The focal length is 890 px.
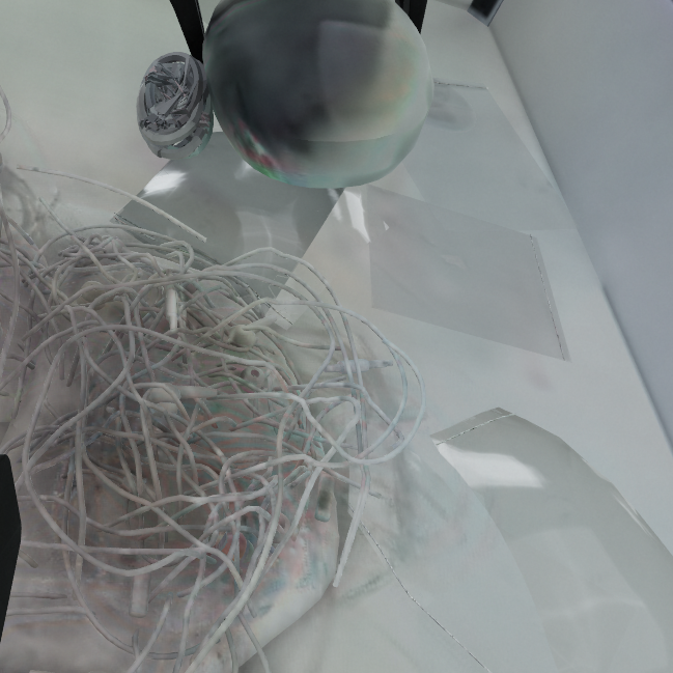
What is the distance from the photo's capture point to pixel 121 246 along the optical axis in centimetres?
38.7

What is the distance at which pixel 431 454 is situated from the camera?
40.2 centimetres

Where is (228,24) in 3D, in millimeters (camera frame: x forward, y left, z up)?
(290, 35, 101)

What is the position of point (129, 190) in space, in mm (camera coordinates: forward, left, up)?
(438, 103, 72)

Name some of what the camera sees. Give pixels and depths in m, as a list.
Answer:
- clear plastic sheet [613, 565]: 0.364 m

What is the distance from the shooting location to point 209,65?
11.35 inches

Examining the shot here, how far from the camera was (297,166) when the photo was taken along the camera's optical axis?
268 millimetres

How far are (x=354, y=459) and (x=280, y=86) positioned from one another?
12.6 centimetres

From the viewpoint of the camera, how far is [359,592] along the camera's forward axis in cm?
34.0

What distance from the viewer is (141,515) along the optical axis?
0.997 feet

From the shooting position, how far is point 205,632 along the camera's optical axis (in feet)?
0.956

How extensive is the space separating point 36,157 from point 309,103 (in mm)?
221

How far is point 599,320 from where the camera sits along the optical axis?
20.68 inches

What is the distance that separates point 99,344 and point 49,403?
3.8 centimetres

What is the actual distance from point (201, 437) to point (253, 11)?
0.492 feet
